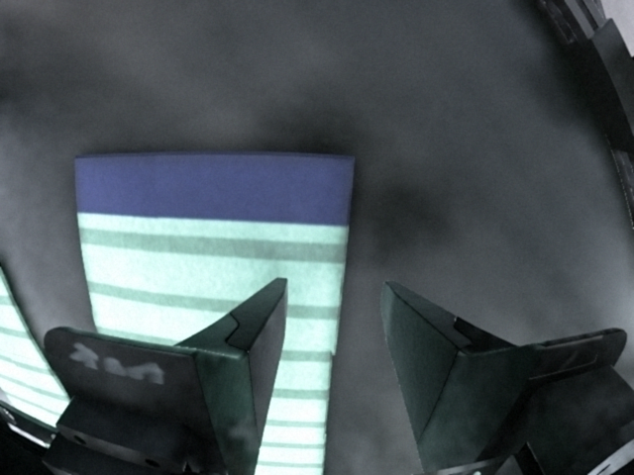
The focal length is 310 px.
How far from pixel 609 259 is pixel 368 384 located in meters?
0.154

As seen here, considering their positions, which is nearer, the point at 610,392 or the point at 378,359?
the point at 610,392

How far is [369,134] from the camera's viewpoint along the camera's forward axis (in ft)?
0.344

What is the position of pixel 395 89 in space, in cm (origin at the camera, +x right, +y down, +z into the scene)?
(2.7, -5.2, 9.9)

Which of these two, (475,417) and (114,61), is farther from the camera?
(114,61)

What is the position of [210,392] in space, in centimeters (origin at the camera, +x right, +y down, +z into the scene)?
(-1.5, 2.2, 3.9)

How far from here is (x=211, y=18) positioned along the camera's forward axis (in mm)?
89

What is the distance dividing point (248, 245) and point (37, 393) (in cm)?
24.0

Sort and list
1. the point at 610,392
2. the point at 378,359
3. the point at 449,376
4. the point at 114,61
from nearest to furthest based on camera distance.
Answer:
the point at 610,392, the point at 449,376, the point at 114,61, the point at 378,359

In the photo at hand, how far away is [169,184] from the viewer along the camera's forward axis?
10.6cm

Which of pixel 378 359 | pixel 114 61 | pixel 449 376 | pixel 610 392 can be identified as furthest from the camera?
pixel 378 359

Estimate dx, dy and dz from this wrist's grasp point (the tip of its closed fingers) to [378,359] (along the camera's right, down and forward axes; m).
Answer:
(0.023, 0.037, 0.028)

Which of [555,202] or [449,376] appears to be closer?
[449,376]

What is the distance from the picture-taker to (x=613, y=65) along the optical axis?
0.243 ft

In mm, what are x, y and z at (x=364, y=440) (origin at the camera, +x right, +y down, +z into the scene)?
(29, 125, 164)

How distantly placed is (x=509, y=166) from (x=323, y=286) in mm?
89

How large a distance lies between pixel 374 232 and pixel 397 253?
0.013 metres

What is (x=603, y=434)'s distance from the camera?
0.086 ft

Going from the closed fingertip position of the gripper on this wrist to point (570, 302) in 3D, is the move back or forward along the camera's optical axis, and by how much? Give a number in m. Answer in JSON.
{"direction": "forward", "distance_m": 0.020}

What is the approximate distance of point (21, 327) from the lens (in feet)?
0.441

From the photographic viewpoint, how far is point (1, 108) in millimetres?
94

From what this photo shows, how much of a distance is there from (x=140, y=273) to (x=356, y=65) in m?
0.118

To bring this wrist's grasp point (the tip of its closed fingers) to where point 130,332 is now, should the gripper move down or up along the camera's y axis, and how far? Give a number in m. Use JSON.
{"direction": "down", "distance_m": 0.026}

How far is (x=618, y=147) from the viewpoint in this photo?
3.88 inches

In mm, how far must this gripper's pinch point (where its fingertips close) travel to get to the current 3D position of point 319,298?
12

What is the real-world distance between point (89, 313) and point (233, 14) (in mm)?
156

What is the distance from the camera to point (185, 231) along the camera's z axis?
112mm
